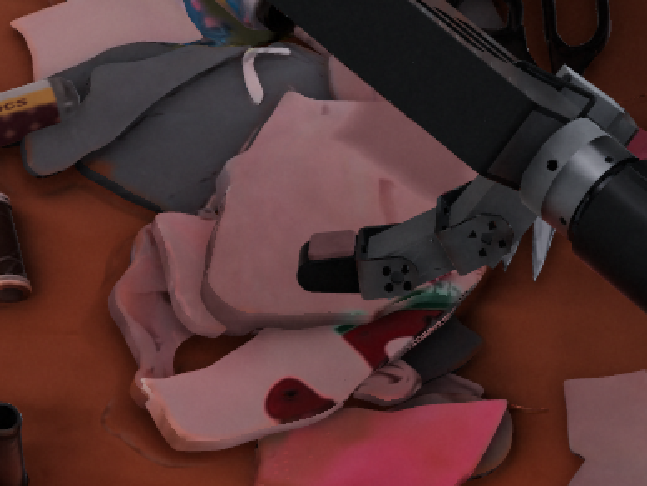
Work out how far the small dark thread spool at column 5, row 476 is from the camera's viewpoint.
Answer: 6.2ft
Work out how far the spot at column 563, row 303 is from the camera's viewpoint.
Answer: 6.5ft
Work out how far the pale pink fabric at column 617, row 405 is from the camera's viewpoint.
Answer: 6.3ft
Work out how far the clear needle tube at column 49, row 109 is from the camera's viewpoint.
Answer: 6.6ft
Work out how far the spot at column 222, row 160 is from the camera's viewpoint.
Answer: 6.6ft
